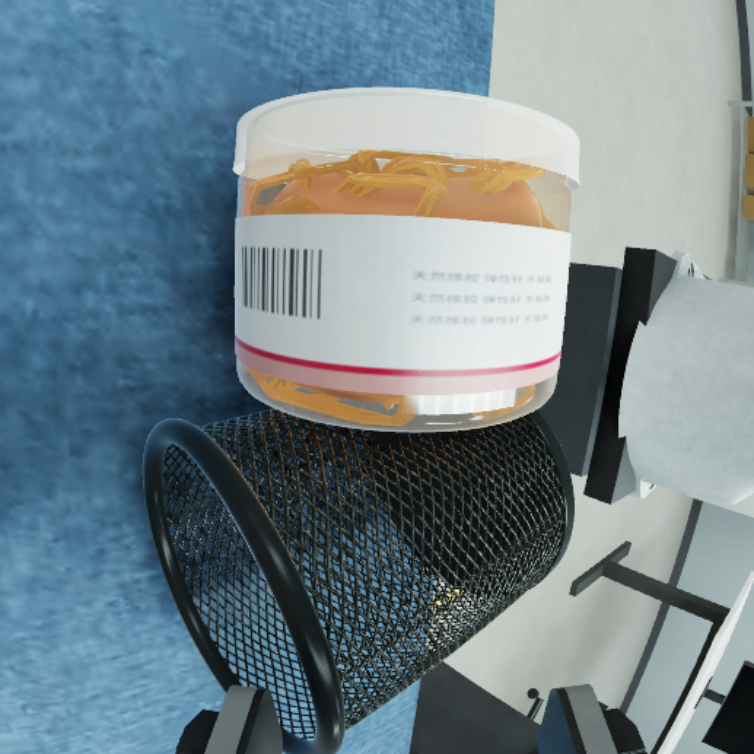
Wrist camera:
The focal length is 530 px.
Q1. Looking at the image, is the black mesh pencil cup near column 447, row 508 situated on the gripper's left or right?
A1. Pretty sure it's right.

Q2. Please state the horizontal and vertical adjustment that aligns the gripper's axis with the surface at column 188, row 719.
A2. You'd go 8.5 cm left and 8.7 cm down.

Q3. What direction, left or right, puts the gripper in line with the surface at column 150, row 181?
A3. Easy: left.

Q4. Moving forward 20 cm along where it's aimed, does the hand stay short of the black mesh pencil cup near column 447, row 508?
A4. No.

